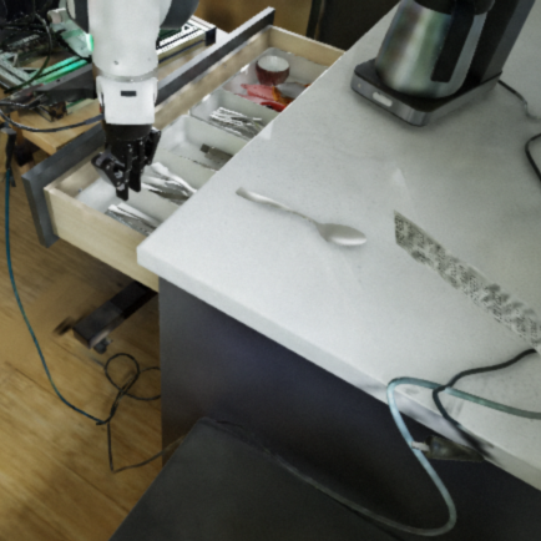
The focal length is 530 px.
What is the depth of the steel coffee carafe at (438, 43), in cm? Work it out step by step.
True span ≈ 14.5 cm
Edge pixels: (390, 24), (472, 56)
Span in pixels = √((472 - 390)² + (56 - 24)²) = 88 px
Depth = focal length · true span / span in pixels = 530 · 14.5 / 88 = 87.3 cm
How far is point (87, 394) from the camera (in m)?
1.57
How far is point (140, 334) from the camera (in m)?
1.72
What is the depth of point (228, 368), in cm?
82.8
